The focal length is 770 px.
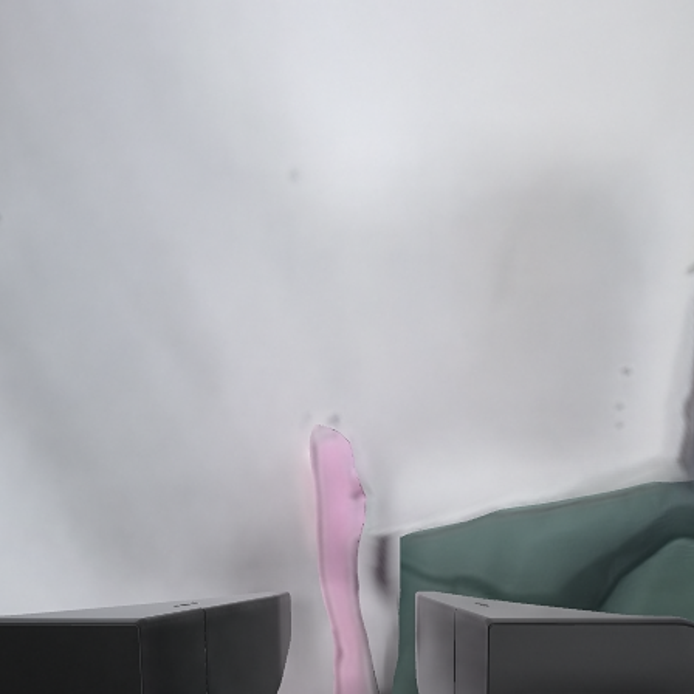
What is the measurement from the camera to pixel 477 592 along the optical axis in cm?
18.0

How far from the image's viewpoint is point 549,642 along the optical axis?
0.088 metres

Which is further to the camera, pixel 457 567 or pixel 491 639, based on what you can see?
pixel 457 567

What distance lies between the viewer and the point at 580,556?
175 millimetres

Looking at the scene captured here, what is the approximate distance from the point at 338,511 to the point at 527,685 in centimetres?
9.9

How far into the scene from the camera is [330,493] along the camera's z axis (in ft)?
0.608

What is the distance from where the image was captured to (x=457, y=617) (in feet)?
0.349

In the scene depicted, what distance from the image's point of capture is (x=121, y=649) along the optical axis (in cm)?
9.2

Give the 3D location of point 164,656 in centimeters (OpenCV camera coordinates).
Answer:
(-2.3, 3.9, 9.8)

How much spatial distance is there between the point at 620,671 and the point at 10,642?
0.238 ft

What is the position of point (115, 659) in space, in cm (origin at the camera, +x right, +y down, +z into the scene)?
(-2.7, 3.7, 9.2)

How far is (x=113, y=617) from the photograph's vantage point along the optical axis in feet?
0.310

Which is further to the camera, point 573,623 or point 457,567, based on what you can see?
point 457,567

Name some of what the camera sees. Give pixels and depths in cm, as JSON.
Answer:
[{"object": "pink fabric strip", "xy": [343, 510], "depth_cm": 18.5}]

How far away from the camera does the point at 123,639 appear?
0.301 ft
